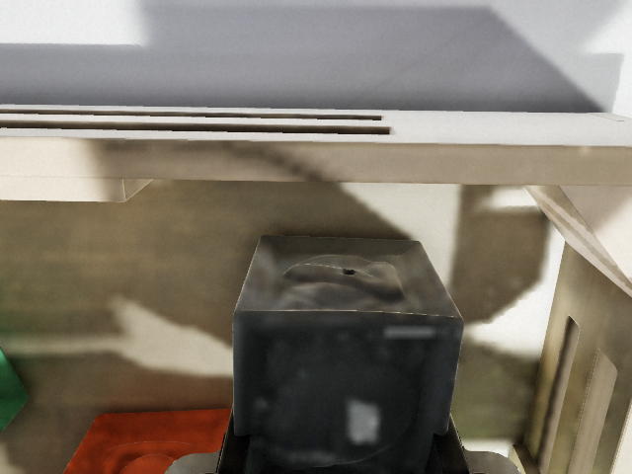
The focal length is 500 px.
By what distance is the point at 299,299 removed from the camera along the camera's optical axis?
125 mm

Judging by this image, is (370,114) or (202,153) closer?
(202,153)

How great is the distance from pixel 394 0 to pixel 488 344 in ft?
0.393

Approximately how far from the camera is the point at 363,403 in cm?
12.3

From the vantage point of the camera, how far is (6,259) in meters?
0.171

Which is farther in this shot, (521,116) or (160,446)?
(160,446)

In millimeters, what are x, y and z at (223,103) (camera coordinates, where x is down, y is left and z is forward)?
(-42, 29, 156)

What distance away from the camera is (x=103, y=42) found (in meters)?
0.150

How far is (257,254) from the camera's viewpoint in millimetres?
148

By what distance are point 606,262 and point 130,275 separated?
5.68 inches

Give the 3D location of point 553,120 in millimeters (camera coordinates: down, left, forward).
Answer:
(-32, -65, 137)

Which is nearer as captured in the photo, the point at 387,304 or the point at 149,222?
the point at 387,304

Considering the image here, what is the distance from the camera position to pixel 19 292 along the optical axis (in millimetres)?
175

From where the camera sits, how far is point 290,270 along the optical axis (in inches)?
5.58

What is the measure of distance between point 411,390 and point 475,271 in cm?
6.2

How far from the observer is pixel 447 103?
0.156 meters

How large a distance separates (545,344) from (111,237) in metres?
0.156
